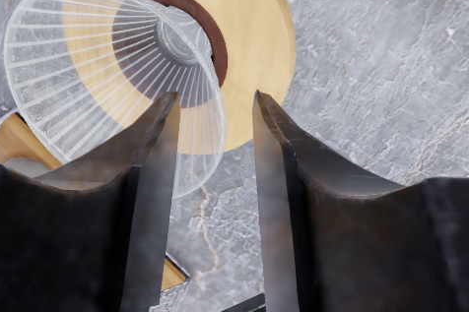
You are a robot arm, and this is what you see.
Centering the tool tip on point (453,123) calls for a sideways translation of 18 centimetres to the right.
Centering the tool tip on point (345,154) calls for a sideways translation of 11 centimetres to the right.
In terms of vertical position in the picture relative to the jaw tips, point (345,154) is further down.
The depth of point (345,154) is 37 centimetres.
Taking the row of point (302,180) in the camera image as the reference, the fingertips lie above it.
